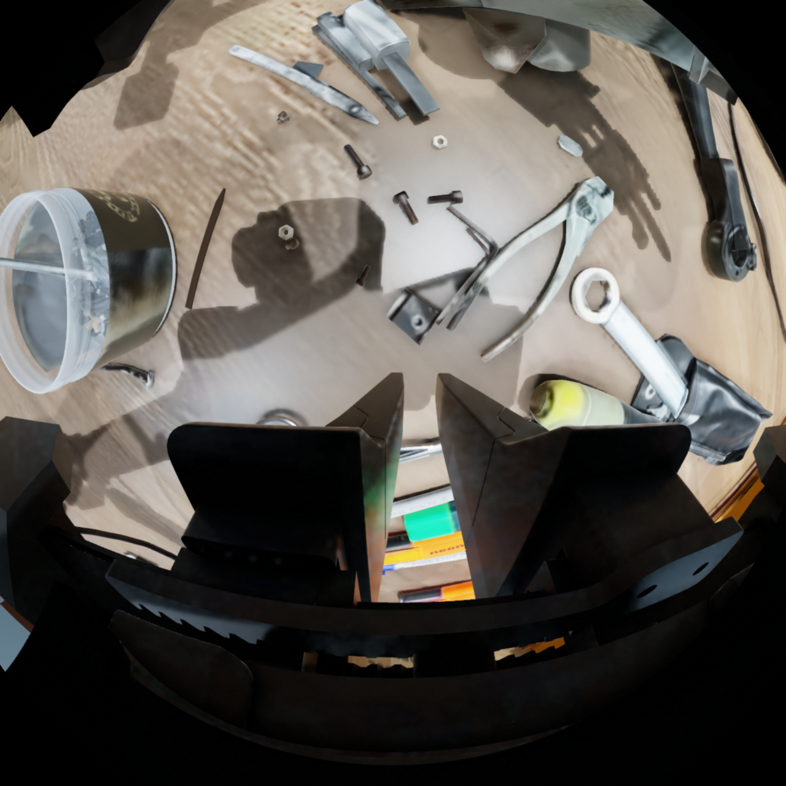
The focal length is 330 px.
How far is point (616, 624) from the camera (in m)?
0.033
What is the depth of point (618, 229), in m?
0.145
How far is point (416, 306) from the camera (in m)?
0.162
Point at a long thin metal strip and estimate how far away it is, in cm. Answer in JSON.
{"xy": [318, 87], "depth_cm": 11.2}
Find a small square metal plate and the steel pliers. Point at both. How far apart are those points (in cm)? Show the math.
Small square metal plate: at (411, 309), depth ≈ 16.2 cm
Steel pliers: at (579, 218), depth ≈ 13.5 cm
Difference across the image ≈ 10.1 cm
Depth difference = 16.2 - 13.5 = 2.7 cm
Distance = √(difference across the image² + depth difference²) = √(10.1² + 2.7²) = 10.5 cm
